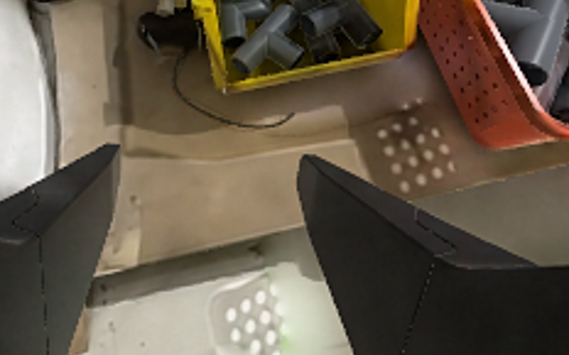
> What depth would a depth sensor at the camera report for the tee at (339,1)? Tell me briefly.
The tee at (339,1) sits about 297 mm away.
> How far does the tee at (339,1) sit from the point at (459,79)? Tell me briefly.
roughly 101 mm
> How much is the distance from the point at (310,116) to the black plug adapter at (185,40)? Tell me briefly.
Just about 117 mm.
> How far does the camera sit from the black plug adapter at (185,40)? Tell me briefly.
Depth: 296 mm.
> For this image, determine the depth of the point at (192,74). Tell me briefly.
315 mm or so.
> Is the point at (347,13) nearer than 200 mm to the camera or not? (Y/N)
N.
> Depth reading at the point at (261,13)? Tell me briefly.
That's 314 mm.
